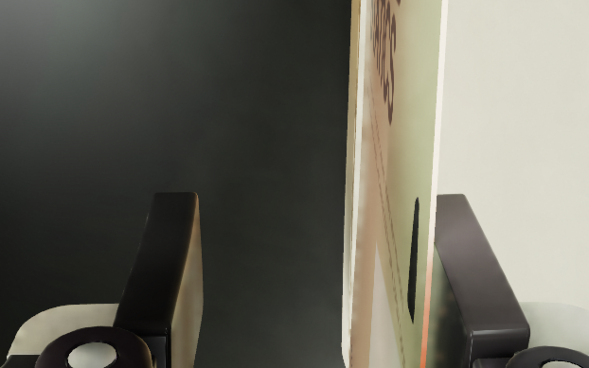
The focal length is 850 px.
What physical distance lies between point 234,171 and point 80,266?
90 mm

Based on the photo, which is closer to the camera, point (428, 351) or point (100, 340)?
point (100, 340)

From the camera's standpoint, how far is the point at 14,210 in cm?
38.5

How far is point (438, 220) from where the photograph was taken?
0.121 m

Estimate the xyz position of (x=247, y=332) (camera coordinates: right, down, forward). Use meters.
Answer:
(-0.022, 0.069, 0.394)

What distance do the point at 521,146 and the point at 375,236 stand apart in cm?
10.2

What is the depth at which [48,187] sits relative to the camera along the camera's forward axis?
0.378 metres

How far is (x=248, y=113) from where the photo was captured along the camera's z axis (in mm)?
352

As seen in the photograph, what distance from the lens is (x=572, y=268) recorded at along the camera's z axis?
1.024 ft

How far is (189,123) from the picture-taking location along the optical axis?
357mm

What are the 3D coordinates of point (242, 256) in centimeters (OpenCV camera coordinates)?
(-2.3, 3.2, 37.9)

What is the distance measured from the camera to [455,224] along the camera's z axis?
4.72 inches

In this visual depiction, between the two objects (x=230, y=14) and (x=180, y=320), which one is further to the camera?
(x=230, y=14)

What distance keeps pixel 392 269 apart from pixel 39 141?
0.240m

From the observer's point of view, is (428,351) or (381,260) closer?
(428,351)

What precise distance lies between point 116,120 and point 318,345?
137 mm

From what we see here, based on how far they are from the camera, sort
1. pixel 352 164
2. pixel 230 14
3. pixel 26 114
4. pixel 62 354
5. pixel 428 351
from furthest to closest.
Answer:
1. pixel 26 114
2. pixel 230 14
3. pixel 352 164
4. pixel 428 351
5. pixel 62 354

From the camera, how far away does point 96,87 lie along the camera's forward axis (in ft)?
1.169

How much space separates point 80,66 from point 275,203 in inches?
3.95

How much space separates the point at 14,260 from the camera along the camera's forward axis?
0.396 m

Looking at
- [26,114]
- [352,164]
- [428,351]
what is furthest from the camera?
[26,114]

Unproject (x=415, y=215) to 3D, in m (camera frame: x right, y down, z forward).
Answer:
(0.018, 0.005, 0.131)

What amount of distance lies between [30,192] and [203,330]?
0.101 metres
